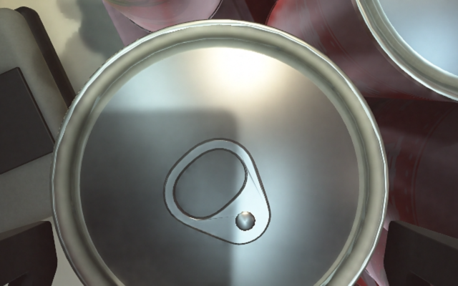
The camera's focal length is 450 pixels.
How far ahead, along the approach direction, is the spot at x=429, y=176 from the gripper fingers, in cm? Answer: Roughly 2.4 cm
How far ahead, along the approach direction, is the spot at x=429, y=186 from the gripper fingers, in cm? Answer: Roughly 2.2 cm
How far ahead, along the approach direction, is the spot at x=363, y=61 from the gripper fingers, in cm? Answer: Roughly 2.5 cm
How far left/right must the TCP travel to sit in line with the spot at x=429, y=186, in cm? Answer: Right 6.4 cm
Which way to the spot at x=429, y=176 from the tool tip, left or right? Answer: Right
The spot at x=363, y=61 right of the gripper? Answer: Yes
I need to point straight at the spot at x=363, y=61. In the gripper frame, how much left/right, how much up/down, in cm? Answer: Right 4.1 cm, up 4.3 cm
